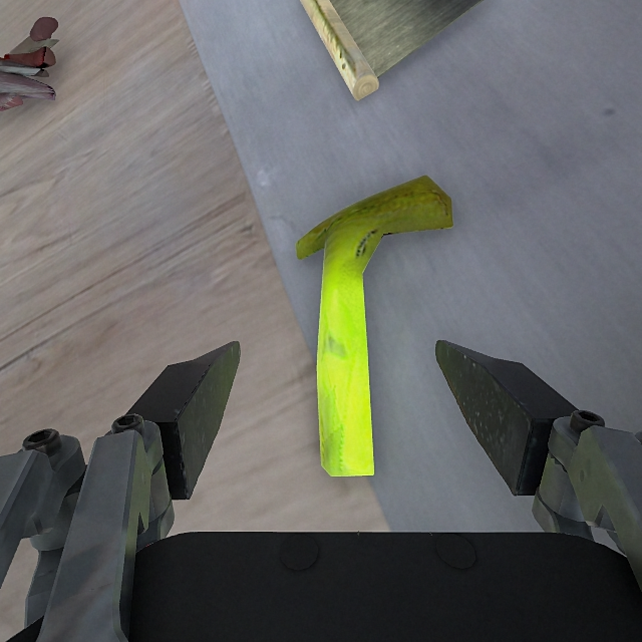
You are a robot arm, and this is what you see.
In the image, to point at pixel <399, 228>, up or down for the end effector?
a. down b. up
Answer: b.
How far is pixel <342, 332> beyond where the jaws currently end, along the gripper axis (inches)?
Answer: 1.0 inches
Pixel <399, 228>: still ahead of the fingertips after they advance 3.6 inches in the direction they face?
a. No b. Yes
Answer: a.
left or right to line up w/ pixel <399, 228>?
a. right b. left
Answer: a.
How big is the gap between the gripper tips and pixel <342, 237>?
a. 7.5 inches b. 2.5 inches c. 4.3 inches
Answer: b.
